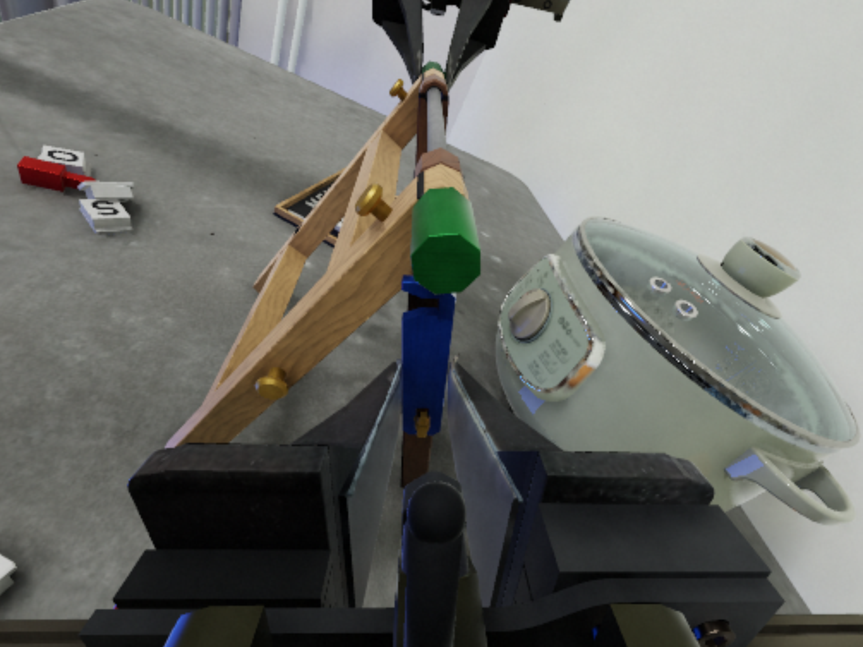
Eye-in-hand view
I'm curious how wide the cap @ (433, 253) is. [millimetres] Tell me briefly. Around 14 mm, I'd say.
Depth to the cap @ (433, 253), please. [millimetres] Tell me briefly. 82 mm.
